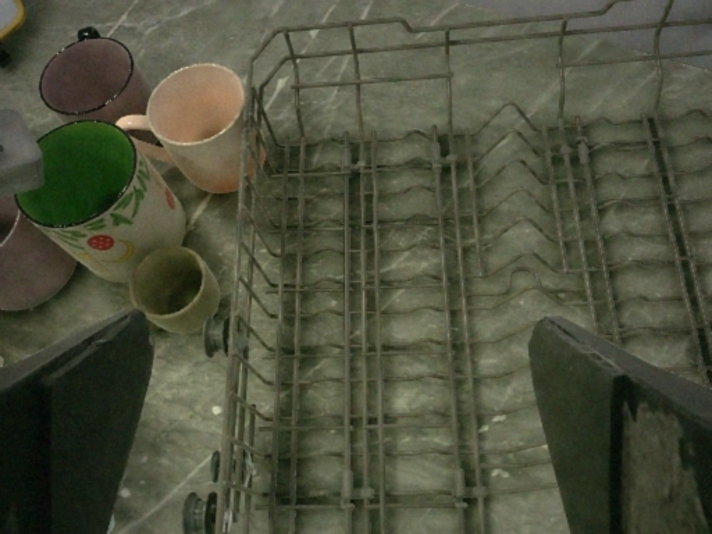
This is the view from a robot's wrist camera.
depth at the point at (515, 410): 48.2 cm
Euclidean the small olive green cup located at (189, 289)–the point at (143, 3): 37.7 cm
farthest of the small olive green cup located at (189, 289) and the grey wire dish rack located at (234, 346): the small olive green cup
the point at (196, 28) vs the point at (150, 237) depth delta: 16.3 cm
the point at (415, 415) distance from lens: 50.1 cm
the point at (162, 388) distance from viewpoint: 54.3 cm
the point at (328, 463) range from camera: 50.0 cm
